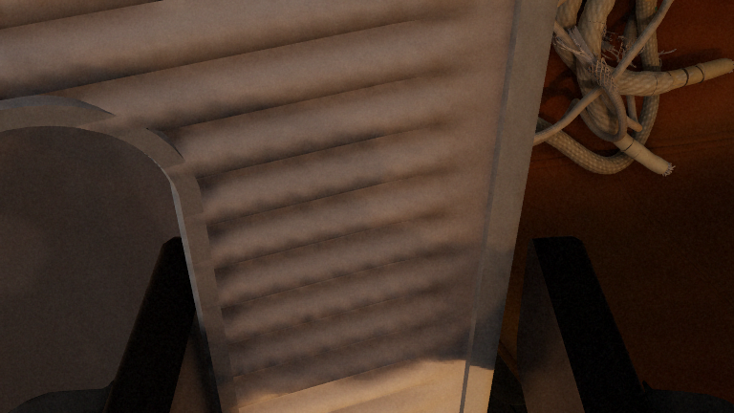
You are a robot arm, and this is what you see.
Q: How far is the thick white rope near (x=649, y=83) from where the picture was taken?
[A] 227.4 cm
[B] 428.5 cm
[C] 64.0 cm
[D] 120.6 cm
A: C
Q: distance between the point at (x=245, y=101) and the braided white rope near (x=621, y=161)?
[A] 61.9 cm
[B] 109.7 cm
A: A
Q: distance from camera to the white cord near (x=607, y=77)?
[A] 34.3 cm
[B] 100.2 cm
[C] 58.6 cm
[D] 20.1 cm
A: C
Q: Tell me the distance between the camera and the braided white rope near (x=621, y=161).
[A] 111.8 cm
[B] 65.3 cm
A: B
